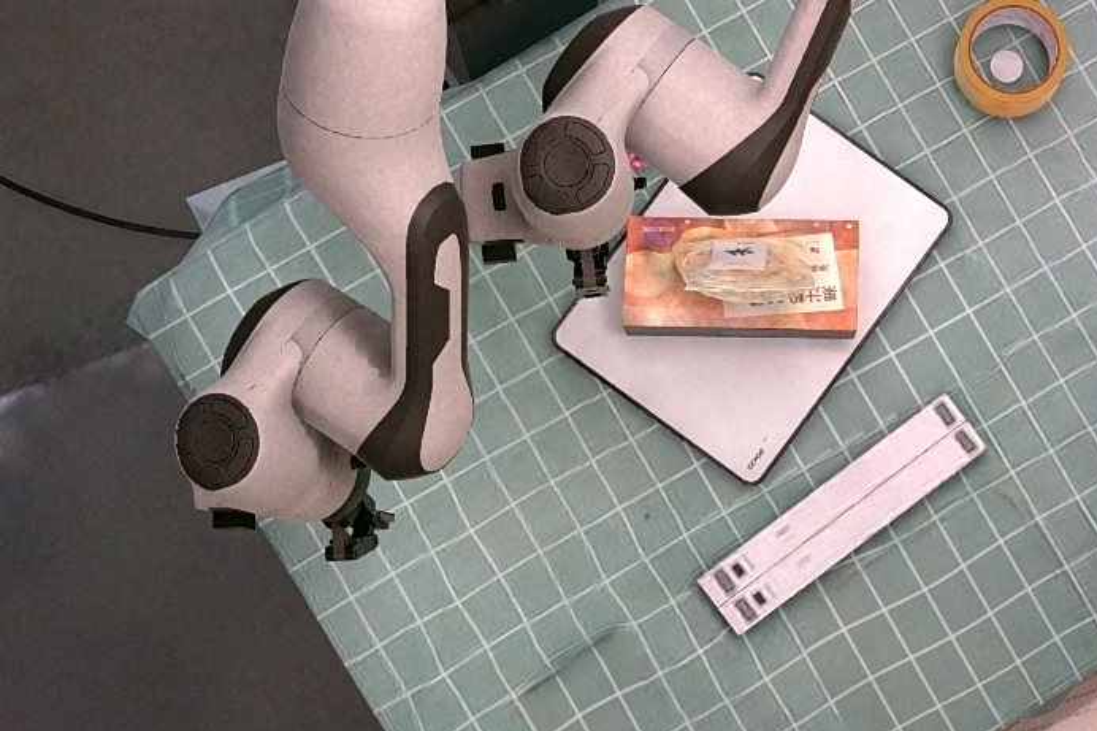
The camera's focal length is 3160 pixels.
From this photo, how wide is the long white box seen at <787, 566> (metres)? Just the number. 0.06
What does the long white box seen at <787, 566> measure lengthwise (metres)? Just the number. 0.27
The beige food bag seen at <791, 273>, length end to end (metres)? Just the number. 0.11
